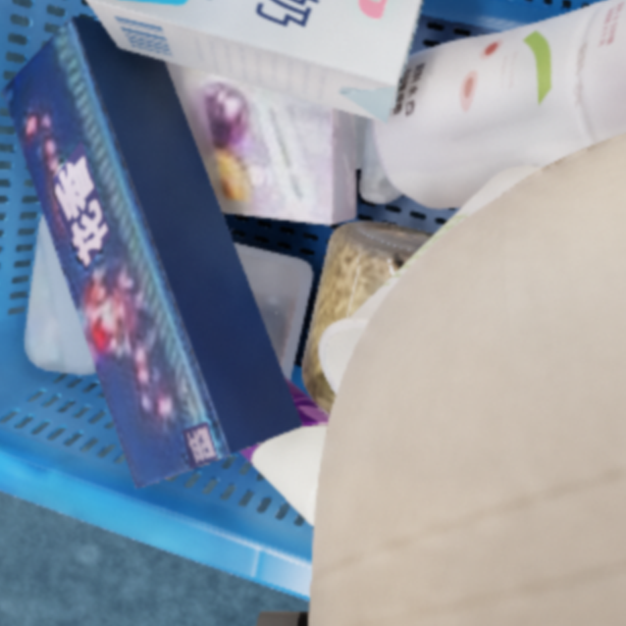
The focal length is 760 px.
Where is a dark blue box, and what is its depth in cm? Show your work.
Pixel: (90, 176)
Edge pixels: (65, 22), (220, 458)
Apparent span = √((220 - 65)² + (458 - 22)²) = 463 px
True span ≈ 16.7 cm
Distance from the camera = focal length × true span / apparent span = 760 × 16.7 / 463 = 27.4 cm
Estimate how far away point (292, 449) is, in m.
0.281
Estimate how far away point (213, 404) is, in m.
0.256
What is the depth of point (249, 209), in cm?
30.9
